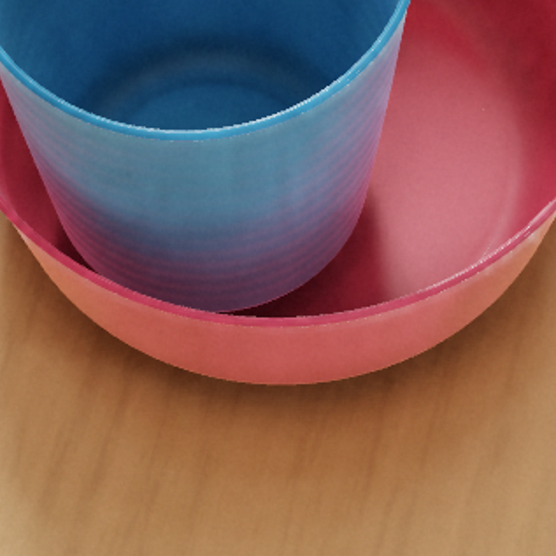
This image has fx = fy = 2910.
the surface at (318, 349) z distance from camera (cm): 48
camera-to-surface at (265, 527) distance (cm): 50
the surface at (25, 79) vs the surface at (455, 34) nearer: surface at (25, 79)
3D dist the surface at (425, 462) to the surface at (455, 34) (cm): 9
depth at the surface at (386, 535) (cm): 50
range the surface at (25, 79) to the surface at (318, 349) (cm): 7
